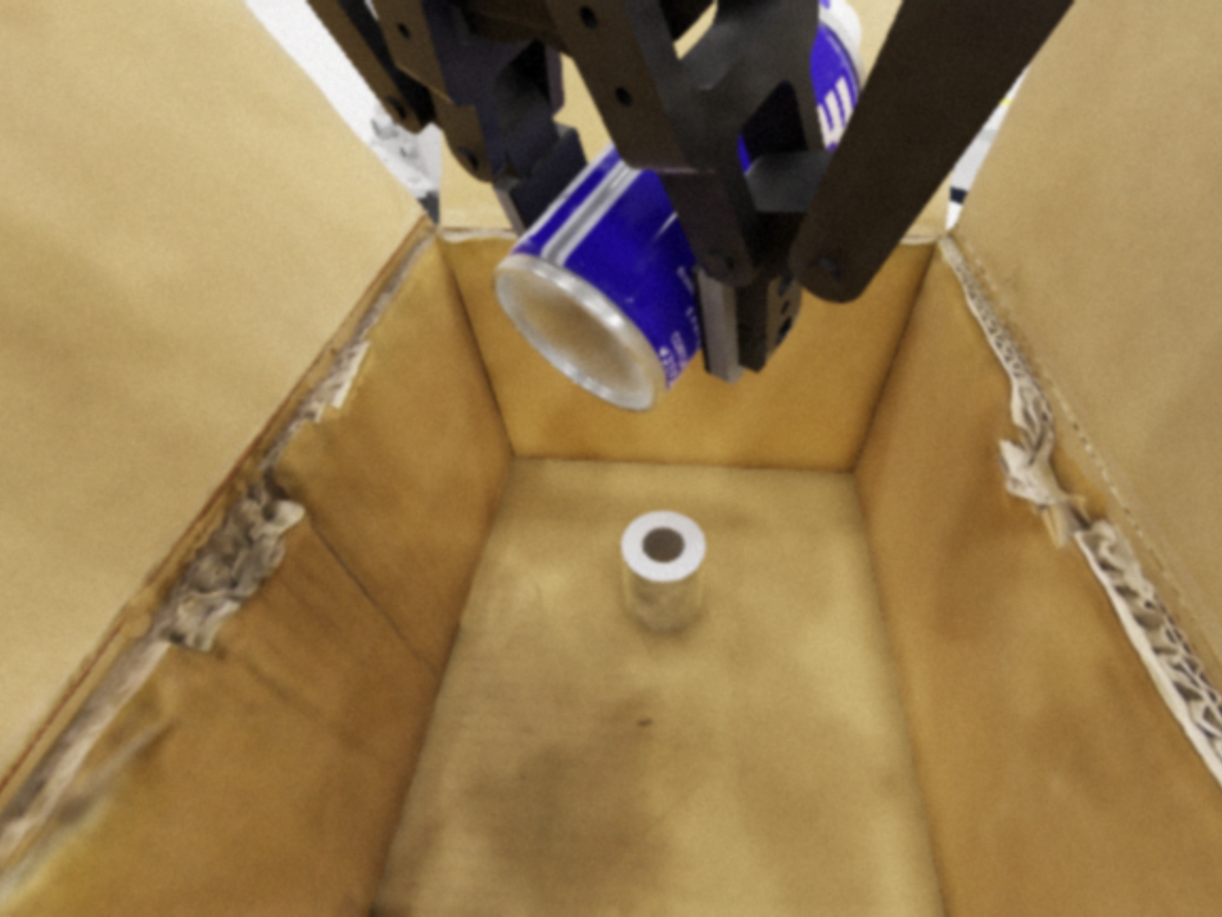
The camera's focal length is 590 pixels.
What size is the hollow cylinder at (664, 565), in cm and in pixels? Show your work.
Actual span ~ 5.9 cm
Endpoints: (664, 512), (664, 632)
Span in pixels = 632 - 512 = 120 px
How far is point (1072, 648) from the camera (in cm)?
15.2
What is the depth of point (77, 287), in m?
0.138
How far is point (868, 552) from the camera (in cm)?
31.8
